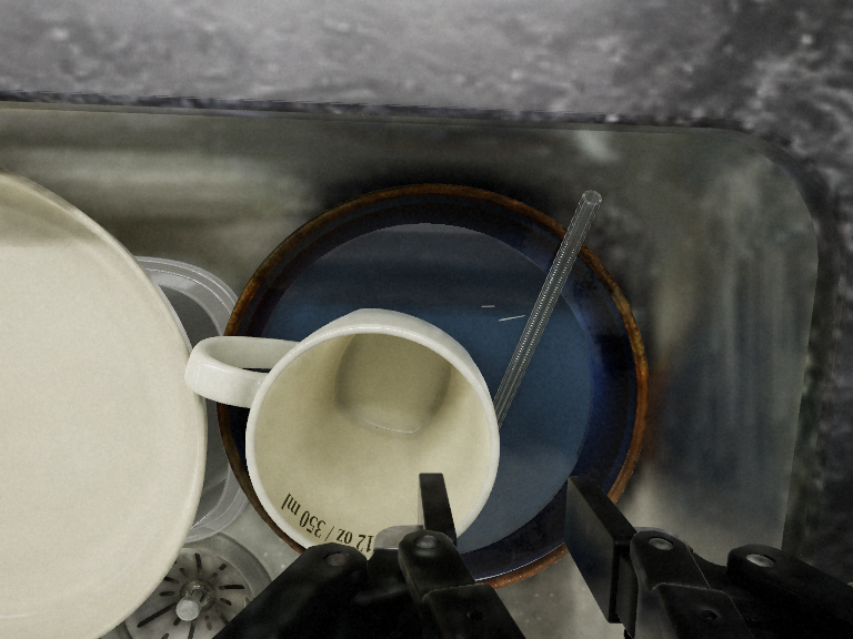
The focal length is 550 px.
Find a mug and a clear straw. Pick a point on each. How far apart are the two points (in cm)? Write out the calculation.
Mug: at (368, 473), depth ≈ 26.6 cm
Clear straw: at (572, 237), depth ≈ 26.6 cm
Difference in the image plane ≈ 15.1 cm
Depth difference = 26.6 − 26.6 = 0.0 cm
Total distance = √(difference in the image plane² + depth difference²) = √(15.1² + 0.0²) = 15.1 cm
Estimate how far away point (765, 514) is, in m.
0.196
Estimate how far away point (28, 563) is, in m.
0.263
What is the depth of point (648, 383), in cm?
28.7
